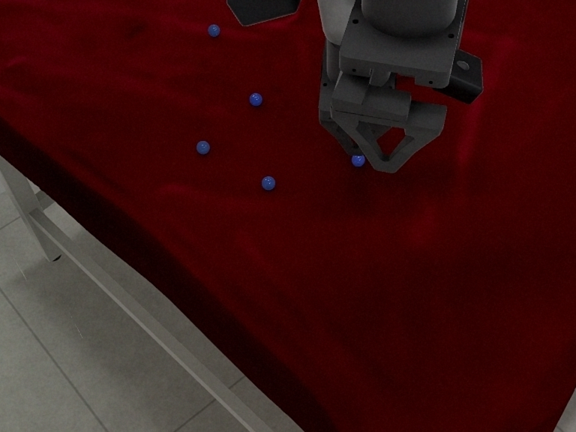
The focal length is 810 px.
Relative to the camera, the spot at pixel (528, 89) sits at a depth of 872 mm.
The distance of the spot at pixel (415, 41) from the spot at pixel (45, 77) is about 568 mm.
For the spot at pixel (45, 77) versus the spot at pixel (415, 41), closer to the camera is the spot at pixel (415, 41).
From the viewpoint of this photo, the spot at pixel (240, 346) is 741 mm away.
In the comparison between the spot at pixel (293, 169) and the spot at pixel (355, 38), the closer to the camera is the spot at pixel (355, 38).
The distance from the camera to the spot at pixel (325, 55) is 732 mm.
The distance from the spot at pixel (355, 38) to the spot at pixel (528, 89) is 459 mm.
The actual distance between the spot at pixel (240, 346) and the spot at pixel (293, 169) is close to 193 mm.
